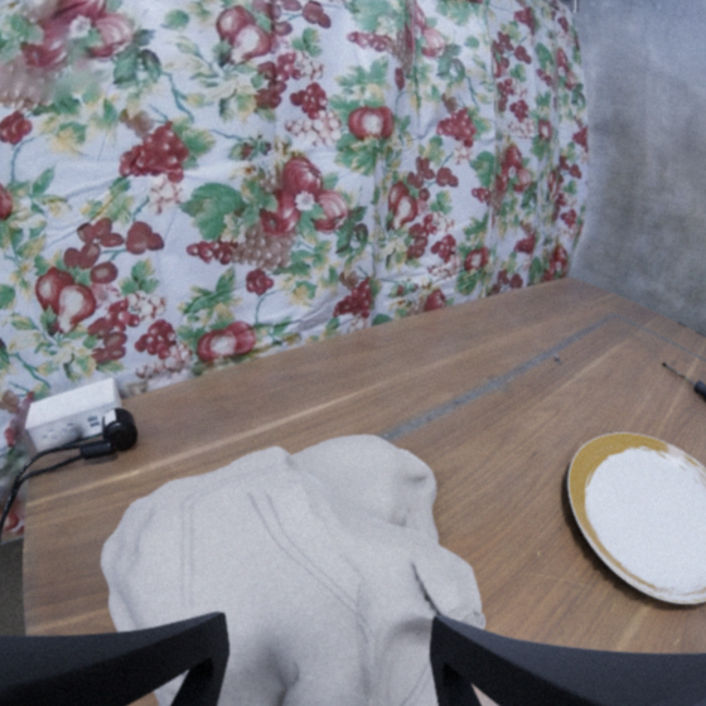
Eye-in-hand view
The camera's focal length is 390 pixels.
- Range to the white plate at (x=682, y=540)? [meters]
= 0.284
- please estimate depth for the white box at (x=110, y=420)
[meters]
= 0.397
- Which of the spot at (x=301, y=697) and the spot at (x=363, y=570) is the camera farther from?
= spot at (x=363, y=570)
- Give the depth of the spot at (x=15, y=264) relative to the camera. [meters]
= 0.357
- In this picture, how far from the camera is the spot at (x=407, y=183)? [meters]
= 0.679
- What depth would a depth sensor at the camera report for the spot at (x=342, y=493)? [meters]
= 0.258
